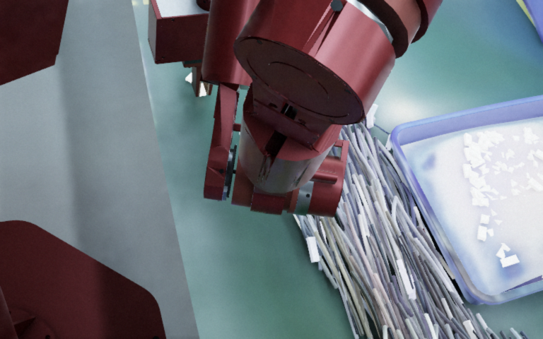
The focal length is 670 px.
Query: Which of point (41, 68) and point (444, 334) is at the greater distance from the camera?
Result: The more distant is point (444, 334).
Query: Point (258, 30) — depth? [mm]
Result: I'd say 349 mm.
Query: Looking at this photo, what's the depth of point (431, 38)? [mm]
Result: Approximately 1089 mm.
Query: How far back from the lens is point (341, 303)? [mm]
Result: 775 mm, roughly.
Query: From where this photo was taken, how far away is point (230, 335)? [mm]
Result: Around 730 mm.
